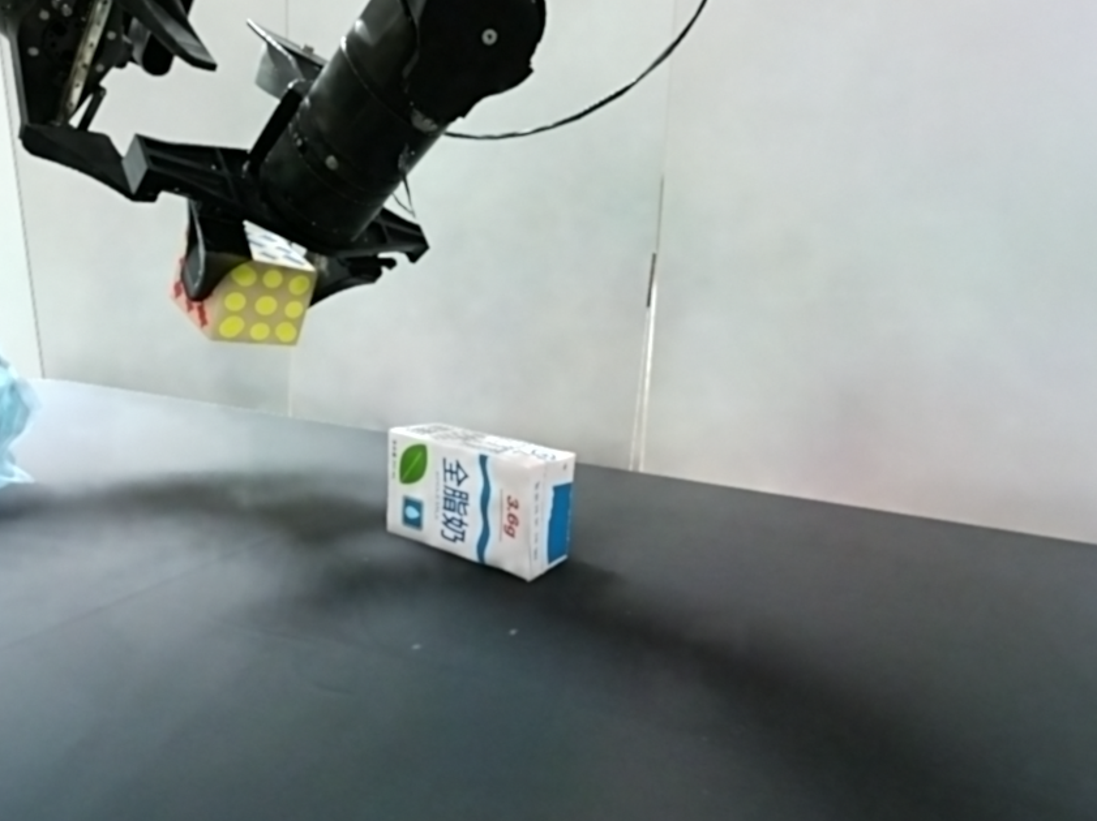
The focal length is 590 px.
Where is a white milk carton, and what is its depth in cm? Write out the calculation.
Pixel: (454, 494)
Endpoints: (388, 480), (568, 521)
Apparent span = √((568 - 388)² + (521 - 480)²) = 185 px
Physical span ≈ 11.2 cm
Depth = focal length × physical span / apparent span = 590 × 11.2 / 185 = 35.7 cm
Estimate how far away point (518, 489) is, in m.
0.31
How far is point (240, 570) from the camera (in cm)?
29.7
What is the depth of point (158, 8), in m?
0.38
